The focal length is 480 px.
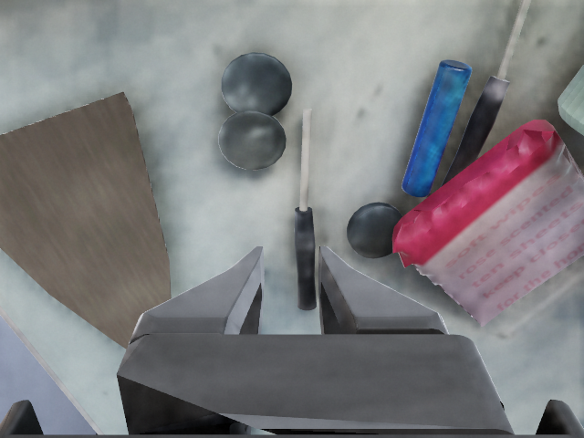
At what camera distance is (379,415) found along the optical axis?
0.268 feet

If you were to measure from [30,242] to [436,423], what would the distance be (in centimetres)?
15.1

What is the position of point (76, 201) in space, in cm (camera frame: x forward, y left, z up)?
(16.4, 7.3, 0.6)

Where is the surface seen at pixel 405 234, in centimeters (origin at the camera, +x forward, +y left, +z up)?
(16.0, -3.8, -0.5)

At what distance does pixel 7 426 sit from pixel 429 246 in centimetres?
12.4

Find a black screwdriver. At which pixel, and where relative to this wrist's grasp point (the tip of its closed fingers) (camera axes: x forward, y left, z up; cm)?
[305, 260], offset (0.0, -0.5, 0.0)

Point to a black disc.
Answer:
(364, 230)

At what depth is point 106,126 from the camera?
5.94 inches

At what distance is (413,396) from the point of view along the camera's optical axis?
8.4 cm

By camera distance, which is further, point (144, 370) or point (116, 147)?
point (116, 147)

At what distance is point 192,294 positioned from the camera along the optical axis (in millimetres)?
116

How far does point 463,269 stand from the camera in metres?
0.172

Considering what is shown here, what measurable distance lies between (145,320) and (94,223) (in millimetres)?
80

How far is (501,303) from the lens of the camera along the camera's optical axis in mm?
191

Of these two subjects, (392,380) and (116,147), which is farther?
(116,147)

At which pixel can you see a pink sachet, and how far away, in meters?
[498, 206], 0.153 meters

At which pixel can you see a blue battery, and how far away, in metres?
(413, 181), 0.157 metres

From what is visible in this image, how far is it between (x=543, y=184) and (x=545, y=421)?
0.088m

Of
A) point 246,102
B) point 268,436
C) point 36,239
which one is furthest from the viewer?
point 36,239

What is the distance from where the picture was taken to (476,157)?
0.157 m

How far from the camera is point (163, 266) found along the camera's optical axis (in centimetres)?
17.6
